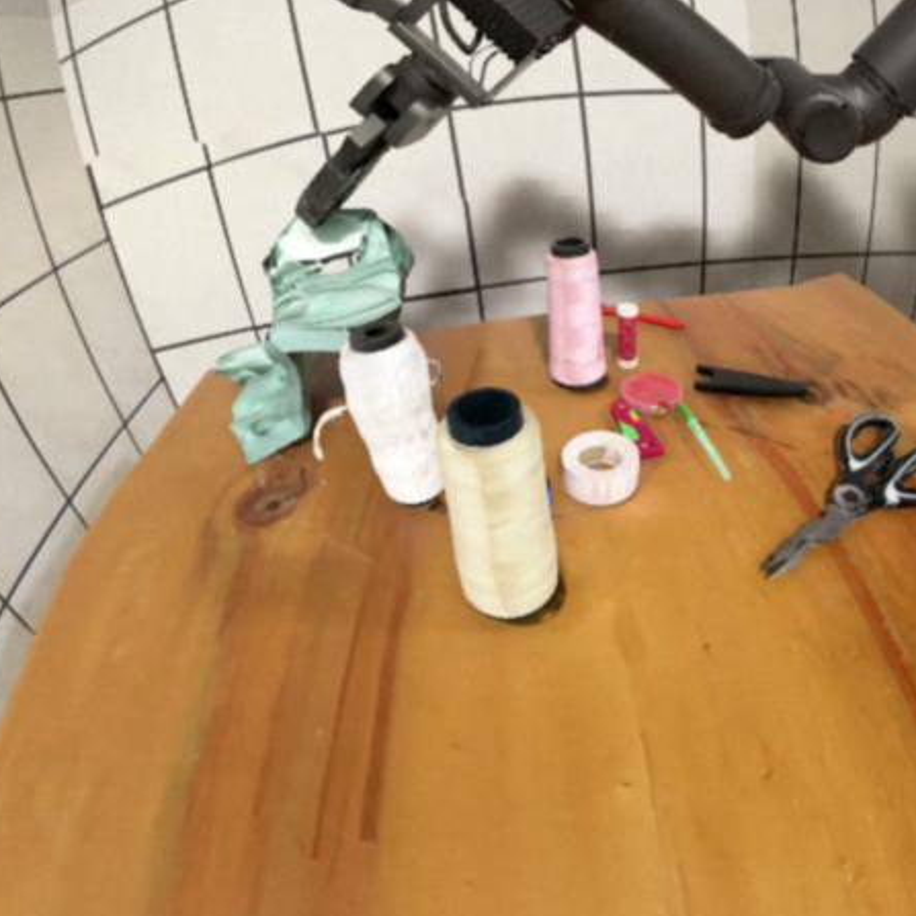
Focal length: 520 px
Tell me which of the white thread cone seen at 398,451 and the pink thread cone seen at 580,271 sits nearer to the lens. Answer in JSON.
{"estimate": "white thread cone"}
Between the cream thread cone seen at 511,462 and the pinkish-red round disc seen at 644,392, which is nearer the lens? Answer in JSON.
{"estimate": "cream thread cone"}
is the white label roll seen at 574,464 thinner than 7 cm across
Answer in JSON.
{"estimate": true}
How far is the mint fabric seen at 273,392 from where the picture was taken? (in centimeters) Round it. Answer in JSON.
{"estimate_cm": 50}
